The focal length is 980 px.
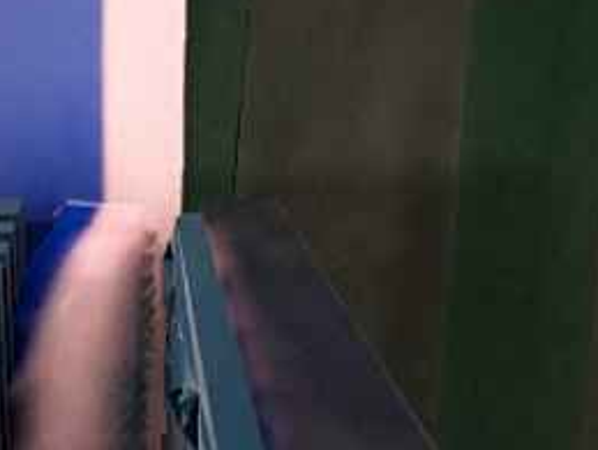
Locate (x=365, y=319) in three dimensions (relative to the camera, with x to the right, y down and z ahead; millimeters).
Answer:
(27, 40, 415)

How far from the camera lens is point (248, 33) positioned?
43.5cm

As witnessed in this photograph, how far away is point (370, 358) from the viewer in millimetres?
48

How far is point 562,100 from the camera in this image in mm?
403

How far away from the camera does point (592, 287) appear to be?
1.298 feet

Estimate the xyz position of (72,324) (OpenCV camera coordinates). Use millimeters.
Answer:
(-15, 6, 62)

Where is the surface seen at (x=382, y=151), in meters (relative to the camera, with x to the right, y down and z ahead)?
(0.032, -0.030, 0.419)

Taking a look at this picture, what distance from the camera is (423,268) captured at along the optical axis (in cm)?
41.2

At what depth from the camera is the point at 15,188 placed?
7.3 cm

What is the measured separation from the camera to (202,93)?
0.437m

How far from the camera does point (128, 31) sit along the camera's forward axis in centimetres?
6.9

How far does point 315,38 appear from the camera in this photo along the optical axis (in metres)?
0.428
